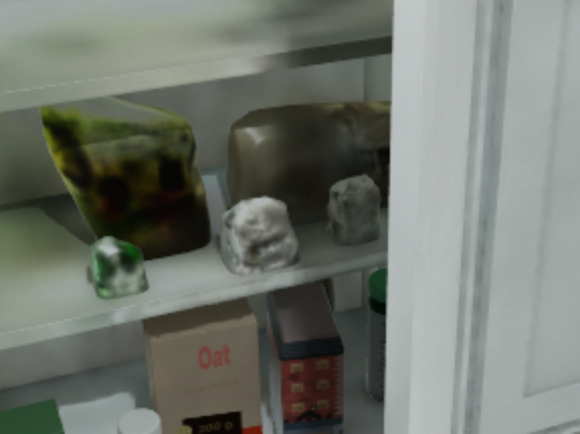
- how far away is the spot at 227,118 from the camera in this shot
(a) 12.4 inches
(b) 19.9 inches
(c) 32.1 inches
(d) 51.5 inches
- (d) 51.5 inches
- Can you tell how far the food container at 300,398 is from the camera?
(a) 96.1 inches
(b) 46.7 inches
- (b) 46.7 inches
- Taking 20 inches as the threshold, is the cupboard door at 457,39 beyond it from the camera?
(a) No
(b) Yes
- (b) Yes
- Between the spot at 290,1 and the food container at 300,398, how far is it?
(a) 9.1 inches
(b) 16.7 inches
- (b) 16.7 inches
